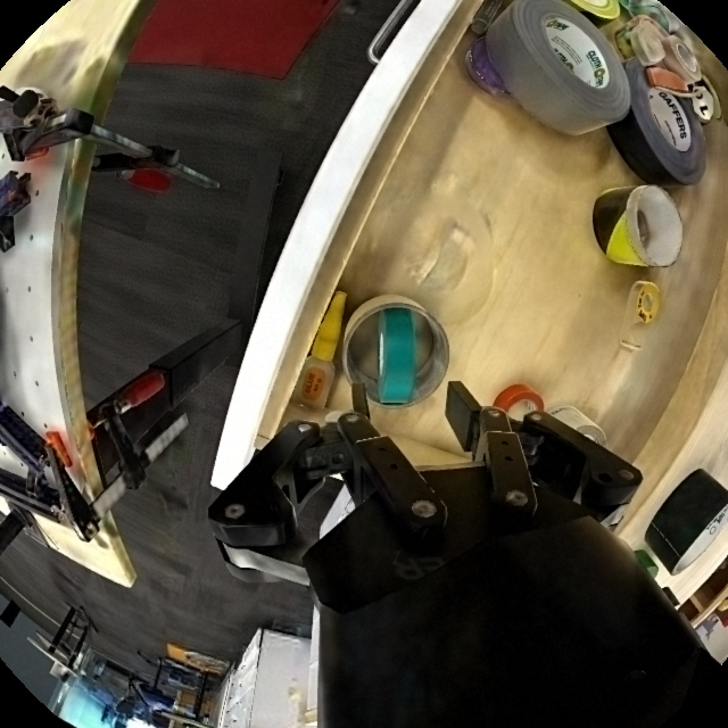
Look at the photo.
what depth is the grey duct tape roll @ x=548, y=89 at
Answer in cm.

Approximately 15.4 cm

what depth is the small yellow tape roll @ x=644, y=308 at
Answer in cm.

Approximately 26.8 cm

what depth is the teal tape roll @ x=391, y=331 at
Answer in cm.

Approximately 20.9 cm

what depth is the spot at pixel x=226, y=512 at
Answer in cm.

Approximately 7.3 cm

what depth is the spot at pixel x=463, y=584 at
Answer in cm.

Approximately 3.7 cm

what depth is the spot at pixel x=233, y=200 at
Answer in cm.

Approximately 86.2 cm

